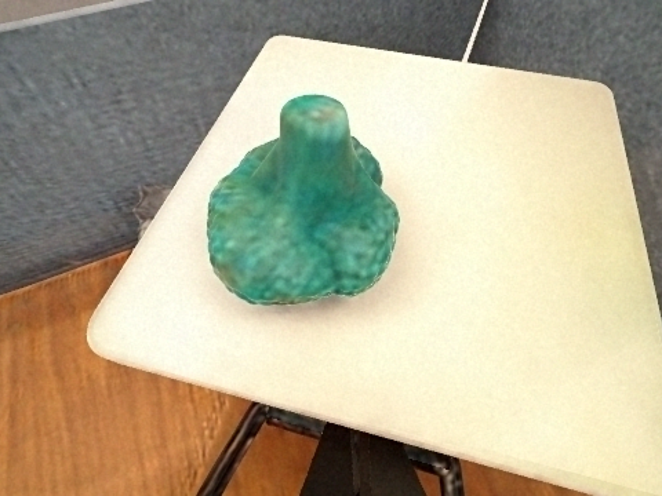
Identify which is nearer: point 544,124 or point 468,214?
point 468,214

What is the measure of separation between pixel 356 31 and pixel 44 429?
10.40 inches

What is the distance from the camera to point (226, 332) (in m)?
0.09

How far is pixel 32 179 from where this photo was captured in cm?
18.0

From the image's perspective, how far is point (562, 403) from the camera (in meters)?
0.08

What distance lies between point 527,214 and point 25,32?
7.61 inches

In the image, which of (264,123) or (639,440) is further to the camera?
(264,123)

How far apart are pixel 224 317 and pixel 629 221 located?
12.9cm

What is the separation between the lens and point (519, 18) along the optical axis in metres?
0.19

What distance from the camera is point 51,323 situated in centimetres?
20.3

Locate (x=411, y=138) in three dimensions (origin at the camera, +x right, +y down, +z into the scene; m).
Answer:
(0.030, -0.041, 0.128)

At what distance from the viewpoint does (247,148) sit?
0.415 ft

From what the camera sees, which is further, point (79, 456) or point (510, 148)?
point (79, 456)

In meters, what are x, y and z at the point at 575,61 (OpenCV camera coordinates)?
(0.124, -0.095, 0.171)

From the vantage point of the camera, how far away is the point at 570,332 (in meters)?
0.09

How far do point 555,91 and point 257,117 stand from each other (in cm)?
12.3

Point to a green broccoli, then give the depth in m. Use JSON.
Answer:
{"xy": [282, 223], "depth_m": 0.076}

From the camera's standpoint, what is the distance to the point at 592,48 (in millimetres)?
162
